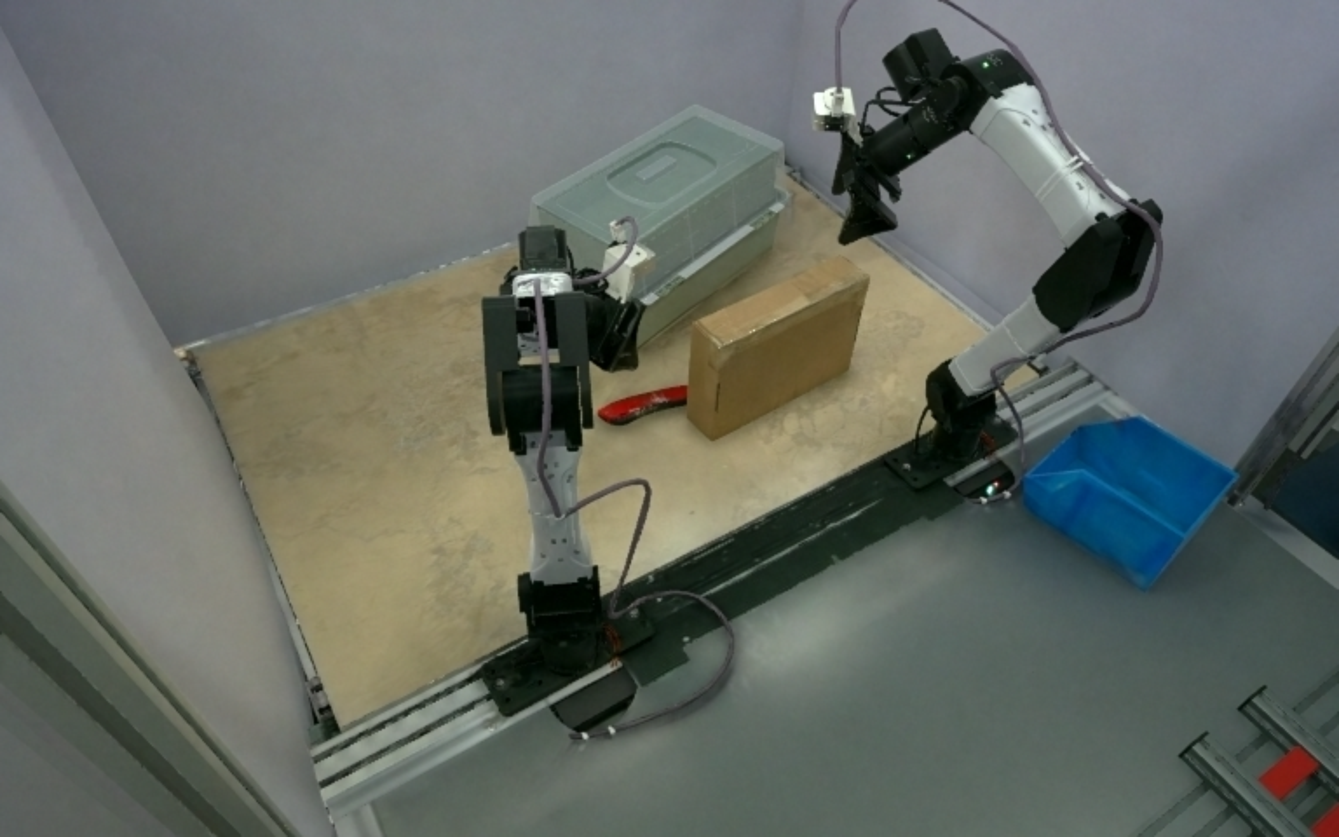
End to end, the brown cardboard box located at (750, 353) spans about 0.9 ft.
